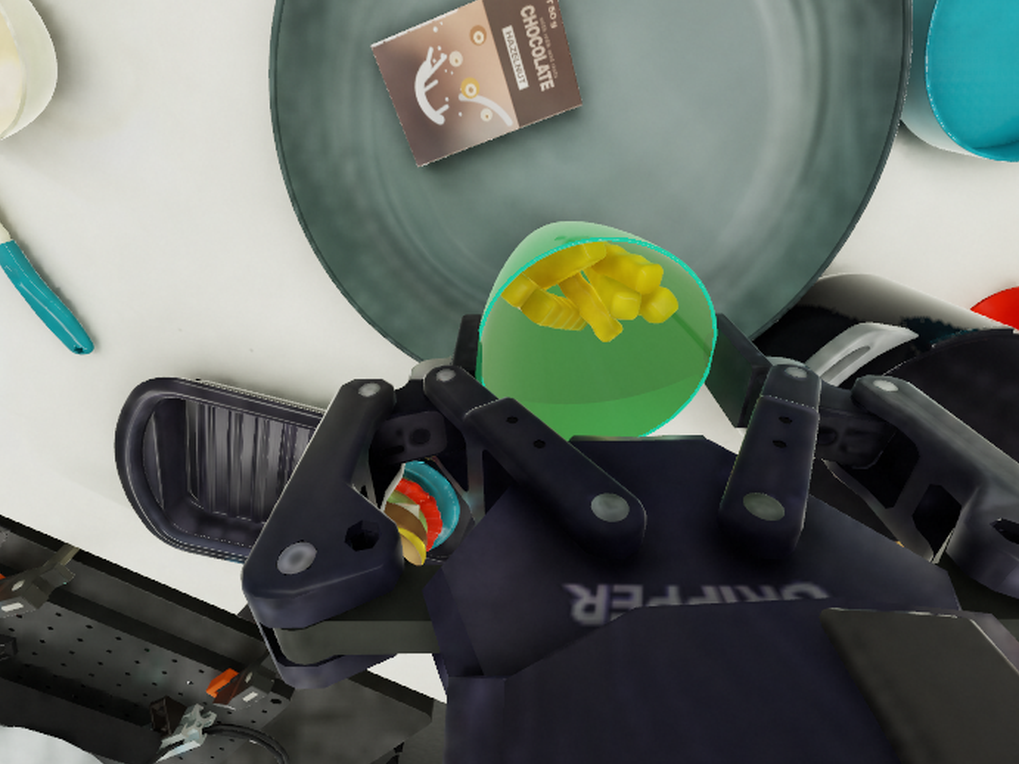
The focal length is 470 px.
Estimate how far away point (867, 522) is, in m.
0.23
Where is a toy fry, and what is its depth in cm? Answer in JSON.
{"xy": [540, 308], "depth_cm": 17.8}
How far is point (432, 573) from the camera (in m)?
0.08
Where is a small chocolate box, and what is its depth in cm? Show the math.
Position in the image: (525, 77)
Endpoints: (393, 104), (565, 37)
Size in the image = sqrt((565 - 393)^2 + (104 - 37)^2) = 185 px
True size ≈ 7.5 cm
Distance from the camera = focal length * true size / size in the image = 470 * 7.5 / 185 = 19.1 cm
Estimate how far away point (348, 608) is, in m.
0.07
